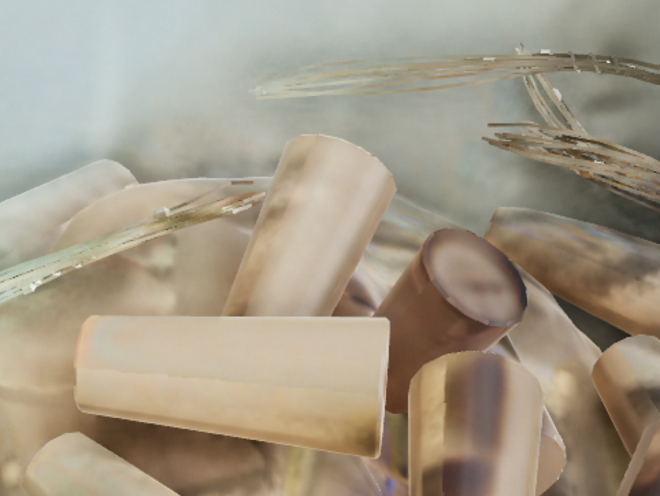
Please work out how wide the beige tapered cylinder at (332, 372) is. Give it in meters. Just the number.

0.018

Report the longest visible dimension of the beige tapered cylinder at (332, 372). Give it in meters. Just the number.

0.048

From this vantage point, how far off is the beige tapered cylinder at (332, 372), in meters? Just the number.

0.223

